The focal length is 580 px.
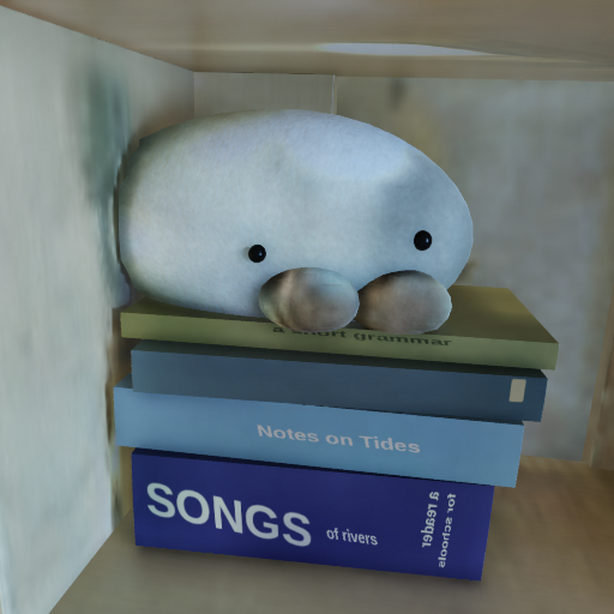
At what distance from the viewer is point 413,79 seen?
0.395 meters

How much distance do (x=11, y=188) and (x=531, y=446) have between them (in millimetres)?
402

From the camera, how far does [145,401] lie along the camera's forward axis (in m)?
0.288

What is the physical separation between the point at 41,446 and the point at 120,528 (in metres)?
0.099

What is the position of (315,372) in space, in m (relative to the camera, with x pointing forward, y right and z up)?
(0.272, 0.004, -0.031)

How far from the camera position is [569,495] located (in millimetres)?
366

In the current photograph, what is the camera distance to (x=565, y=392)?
0.436 m

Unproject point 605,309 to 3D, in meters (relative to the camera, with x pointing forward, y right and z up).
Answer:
(0.414, 0.214, -0.002)

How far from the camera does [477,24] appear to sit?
20.7 cm

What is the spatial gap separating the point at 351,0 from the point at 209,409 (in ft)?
0.624

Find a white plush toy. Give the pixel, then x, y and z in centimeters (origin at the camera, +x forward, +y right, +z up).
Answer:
(300, 216), at (25.5, -0.3, 4.0)

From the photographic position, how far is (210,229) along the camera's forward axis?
266 millimetres

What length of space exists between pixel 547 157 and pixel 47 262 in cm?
32.4

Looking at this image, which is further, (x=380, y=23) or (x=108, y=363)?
(x=108, y=363)

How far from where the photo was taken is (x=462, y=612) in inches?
10.69

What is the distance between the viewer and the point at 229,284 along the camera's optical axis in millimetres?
275

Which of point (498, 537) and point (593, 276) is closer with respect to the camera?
point (498, 537)

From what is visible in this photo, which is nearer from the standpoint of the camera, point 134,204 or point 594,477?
point 134,204
